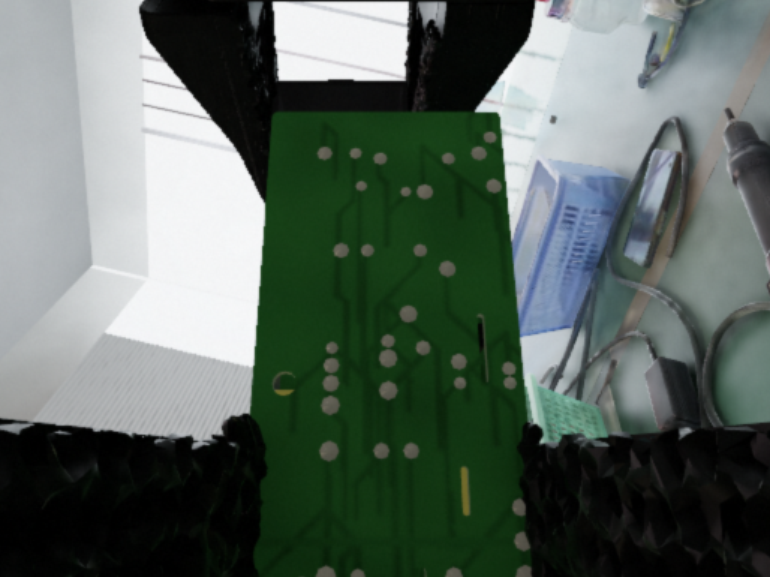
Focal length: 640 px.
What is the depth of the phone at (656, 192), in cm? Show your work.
True size ~ 13.8 cm
Edge pixels: (636, 262), (669, 150)
Size in pixels = sqrt((669 - 636)**2 + (262 - 150)**2) = 117 px
Depth = focal length * true size / size in pixels = 640 * 13.8 / 117 = 75.5 cm
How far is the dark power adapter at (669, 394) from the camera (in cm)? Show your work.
True size ~ 4.2 cm
Edge pixels: (650, 399), (694, 388)
Size in pixels = sqrt((694 - 650)**2 + (399 - 388)**2) = 45 px
Depth = focal length * true size / size in pixels = 640 * 4.2 / 45 = 59.7 cm
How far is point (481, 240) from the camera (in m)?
0.092
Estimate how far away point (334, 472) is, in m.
0.080
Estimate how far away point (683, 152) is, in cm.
72.3
